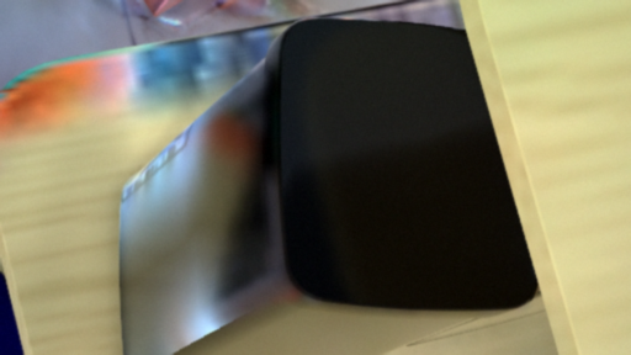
### Need the camera-distance difference: the point at (x=148, y=146) minus the point at (x=292, y=52). Answer in centimetres.
25.3cm

### Distance between the point at (x=227, y=163) and the point at (x=85, y=157) please
Answer in centimetres.
19.7cm

### Calculate the distance from the point at (x=110, y=185) to the point at (x=292, y=52). Answer in centimetres.
26.6cm

### Give me the range from the camera to the point at (x=110, y=185). Answer in centimetres.
104.2cm

### What distance separates the point at (x=148, y=146) from the point at (x=128, y=312), in centimetres?
9.7cm

### From the viewpoint of this shot, is the point at (x=1, y=171) under 200cm away? (Y/N)
Y

### depth of the point at (x=227, y=163)
Answer in centimetres.
86.2cm

### Give me the range from the camera to the point at (x=85, y=157). Answer in centimetres.
104.1cm

